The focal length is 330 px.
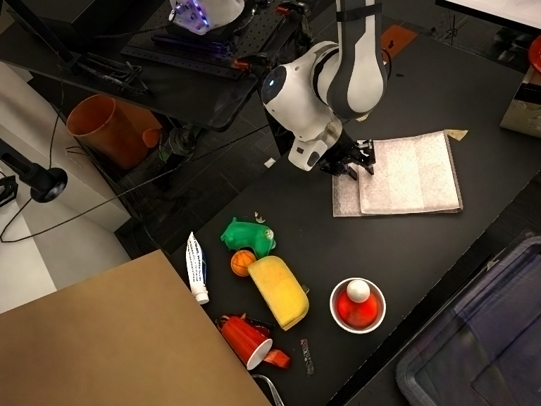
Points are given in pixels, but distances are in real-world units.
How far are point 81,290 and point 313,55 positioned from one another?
63.9cm

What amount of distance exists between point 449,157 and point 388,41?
5.300 ft

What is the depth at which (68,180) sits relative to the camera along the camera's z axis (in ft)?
4.68

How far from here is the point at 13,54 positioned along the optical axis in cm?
121.0

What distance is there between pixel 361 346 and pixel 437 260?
0.796 ft

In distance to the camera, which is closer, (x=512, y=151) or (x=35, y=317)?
(x=35, y=317)

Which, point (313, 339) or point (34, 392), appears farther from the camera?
point (313, 339)

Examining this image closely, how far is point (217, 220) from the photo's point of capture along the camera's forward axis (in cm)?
88.2

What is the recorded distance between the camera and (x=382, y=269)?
72.1 cm

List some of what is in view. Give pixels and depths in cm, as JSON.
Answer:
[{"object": "green frog toy", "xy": [232, 235], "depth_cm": 78.0}, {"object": "white tube", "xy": [196, 271], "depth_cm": 79.4}, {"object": "yellow sponge", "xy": [268, 271], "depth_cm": 69.9}, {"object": "orange bucket", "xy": [98, 120], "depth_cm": 204.3}, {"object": "red cup", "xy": [252, 339], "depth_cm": 65.5}]

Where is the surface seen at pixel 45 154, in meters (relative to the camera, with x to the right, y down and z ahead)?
(-0.893, -0.192, 1.311)

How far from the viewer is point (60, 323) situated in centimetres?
60.2

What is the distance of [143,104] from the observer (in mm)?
897

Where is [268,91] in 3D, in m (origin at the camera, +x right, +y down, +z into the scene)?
(-0.004, -0.199, 0.589)

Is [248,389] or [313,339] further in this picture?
[313,339]

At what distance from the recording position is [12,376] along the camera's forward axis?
0.52m

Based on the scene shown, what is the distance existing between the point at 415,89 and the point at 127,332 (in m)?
0.93

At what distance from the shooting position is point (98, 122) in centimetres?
205.2
